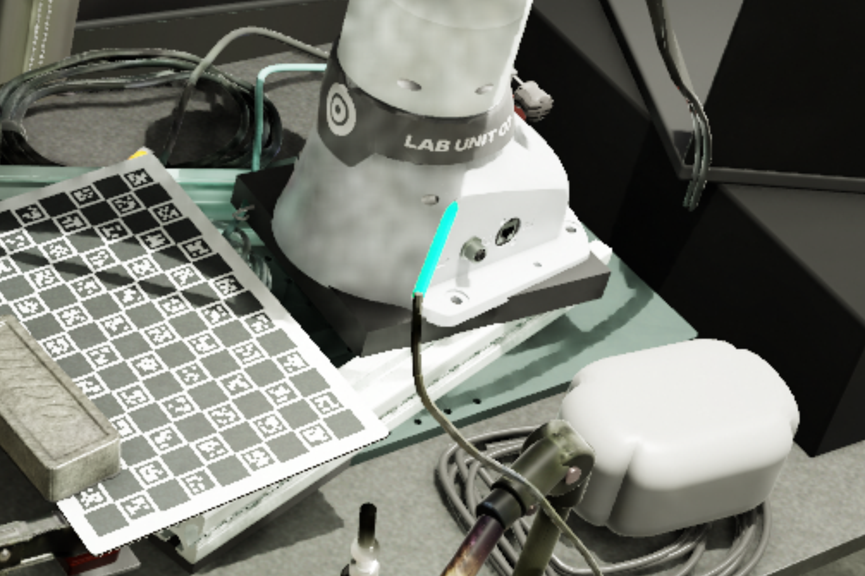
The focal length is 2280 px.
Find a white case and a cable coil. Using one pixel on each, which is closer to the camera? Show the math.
White case: pixel (707, 453), depth ≈ 141.2 cm
Cable coil: pixel (12, 114), depth ≈ 165.6 cm
Depths: 141.2 < 165.6
Answer: white case
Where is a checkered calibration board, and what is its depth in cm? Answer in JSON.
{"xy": [208, 404], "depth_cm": 137.6}
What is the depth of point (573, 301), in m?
1.558
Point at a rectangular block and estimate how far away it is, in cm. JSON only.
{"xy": [26, 423], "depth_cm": 131.5}
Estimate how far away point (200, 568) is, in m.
1.359
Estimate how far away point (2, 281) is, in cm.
144.4
